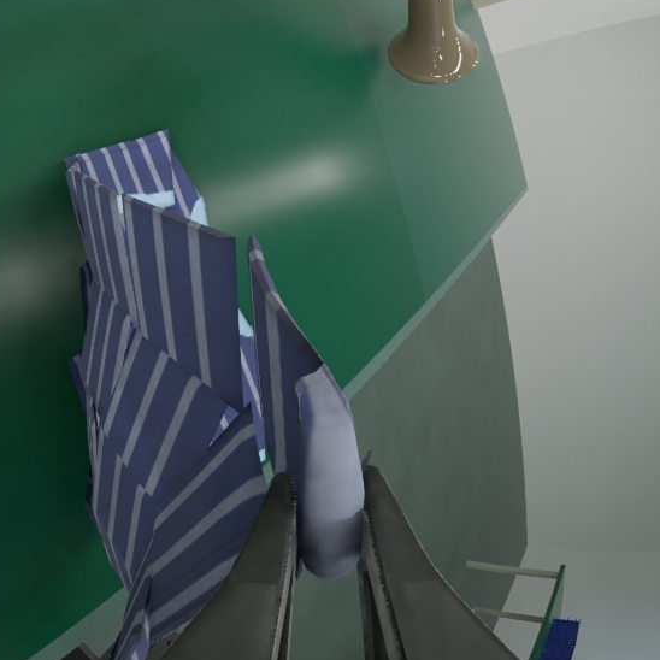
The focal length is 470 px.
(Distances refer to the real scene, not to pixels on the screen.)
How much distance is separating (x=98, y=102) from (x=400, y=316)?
1.874 feet

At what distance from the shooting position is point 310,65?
1.987 ft

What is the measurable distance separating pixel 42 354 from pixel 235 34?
16.89 inches

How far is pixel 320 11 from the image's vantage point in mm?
633

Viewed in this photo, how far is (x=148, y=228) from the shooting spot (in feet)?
0.60

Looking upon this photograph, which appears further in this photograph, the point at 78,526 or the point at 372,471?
the point at 78,526

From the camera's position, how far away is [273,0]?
1.780ft

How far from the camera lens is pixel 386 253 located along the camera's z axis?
0.75 meters

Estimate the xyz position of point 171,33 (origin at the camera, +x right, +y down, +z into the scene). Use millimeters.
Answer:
(-166, -311, 410)

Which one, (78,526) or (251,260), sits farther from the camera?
(78,526)

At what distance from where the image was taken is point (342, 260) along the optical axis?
654mm

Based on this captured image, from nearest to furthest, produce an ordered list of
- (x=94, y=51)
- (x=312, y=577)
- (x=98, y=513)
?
1. (x=98, y=513)
2. (x=94, y=51)
3. (x=312, y=577)

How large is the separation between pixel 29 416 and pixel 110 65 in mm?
319

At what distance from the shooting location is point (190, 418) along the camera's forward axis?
0.20 m

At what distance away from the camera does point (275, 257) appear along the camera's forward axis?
543 millimetres

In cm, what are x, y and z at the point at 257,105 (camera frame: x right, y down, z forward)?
(-8.6, -26.8, 51.8)

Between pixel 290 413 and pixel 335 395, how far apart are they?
0.04 m

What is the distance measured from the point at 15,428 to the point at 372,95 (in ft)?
2.40

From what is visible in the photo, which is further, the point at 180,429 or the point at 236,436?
the point at 180,429

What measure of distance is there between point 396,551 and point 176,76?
0.49m

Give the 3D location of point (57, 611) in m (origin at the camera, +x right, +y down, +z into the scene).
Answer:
(-0.224, 0.252, 0.313)

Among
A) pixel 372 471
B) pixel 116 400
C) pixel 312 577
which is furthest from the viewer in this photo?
pixel 312 577

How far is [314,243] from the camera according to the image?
0.60m
